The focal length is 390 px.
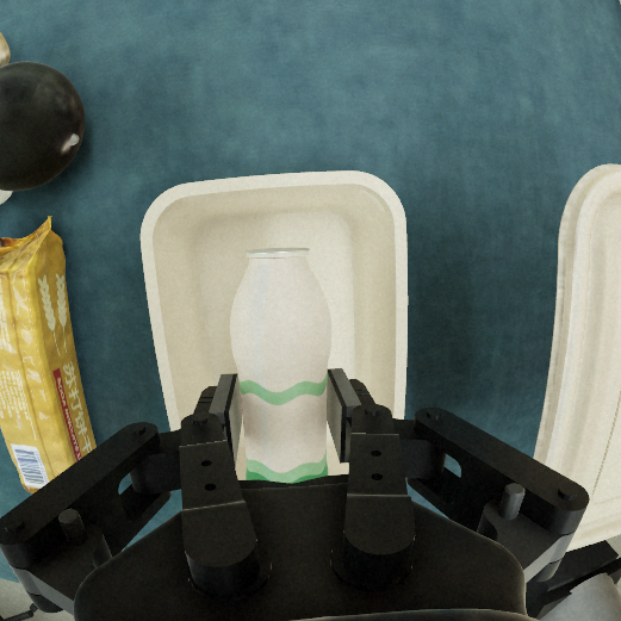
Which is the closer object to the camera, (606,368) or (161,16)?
(606,368)

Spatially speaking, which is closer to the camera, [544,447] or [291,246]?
[544,447]

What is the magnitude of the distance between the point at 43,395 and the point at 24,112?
151 millimetres

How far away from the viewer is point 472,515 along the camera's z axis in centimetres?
8.7

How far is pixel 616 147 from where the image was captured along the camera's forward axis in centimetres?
23.1

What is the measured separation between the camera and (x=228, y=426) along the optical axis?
0.117m

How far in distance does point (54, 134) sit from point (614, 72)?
409 millimetres

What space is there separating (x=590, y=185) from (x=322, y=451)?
143 millimetres

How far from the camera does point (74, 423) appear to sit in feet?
0.679

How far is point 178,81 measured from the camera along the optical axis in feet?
0.646

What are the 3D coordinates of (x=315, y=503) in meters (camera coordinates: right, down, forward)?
(0.001, 0.040, 0.075)

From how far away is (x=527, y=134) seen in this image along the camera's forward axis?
0.733 feet

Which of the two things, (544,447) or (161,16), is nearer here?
(544,447)

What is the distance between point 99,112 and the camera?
0.639ft

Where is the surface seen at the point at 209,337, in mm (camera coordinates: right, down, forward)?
(-61, 16, 230)

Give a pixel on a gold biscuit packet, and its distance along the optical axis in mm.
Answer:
(35, 274), 172 mm

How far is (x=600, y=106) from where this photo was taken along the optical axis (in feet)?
0.730

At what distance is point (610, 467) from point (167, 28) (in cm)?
33.9
